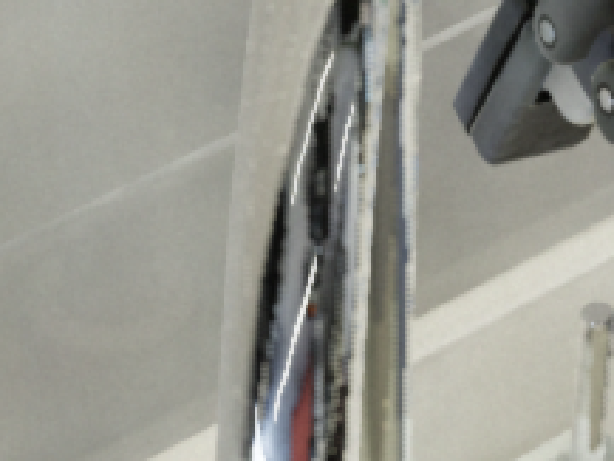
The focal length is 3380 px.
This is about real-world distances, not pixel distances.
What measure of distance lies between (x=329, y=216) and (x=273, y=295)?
0.060 ft

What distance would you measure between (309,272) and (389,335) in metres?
0.237

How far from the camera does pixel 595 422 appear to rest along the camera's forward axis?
3.142ft

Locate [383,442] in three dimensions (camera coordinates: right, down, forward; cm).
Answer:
(2.0, 5.6, 88.7)

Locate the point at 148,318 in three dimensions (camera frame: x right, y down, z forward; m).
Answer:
(-0.043, 0.024, 0.917)

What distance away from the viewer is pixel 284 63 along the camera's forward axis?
0.643 metres

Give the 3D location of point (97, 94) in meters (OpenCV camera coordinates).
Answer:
(-0.053, -0.035, 0.859)

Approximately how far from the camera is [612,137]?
21.26 inches

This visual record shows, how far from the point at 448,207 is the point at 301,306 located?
34.9cm

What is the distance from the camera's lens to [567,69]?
0.559m

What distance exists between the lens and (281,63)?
643mm

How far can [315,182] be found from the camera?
2.076 feet

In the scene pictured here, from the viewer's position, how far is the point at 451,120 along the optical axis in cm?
95.4

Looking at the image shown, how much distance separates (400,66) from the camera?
2.665ft

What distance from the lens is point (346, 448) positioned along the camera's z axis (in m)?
0.634

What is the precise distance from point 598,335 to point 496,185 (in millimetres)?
69
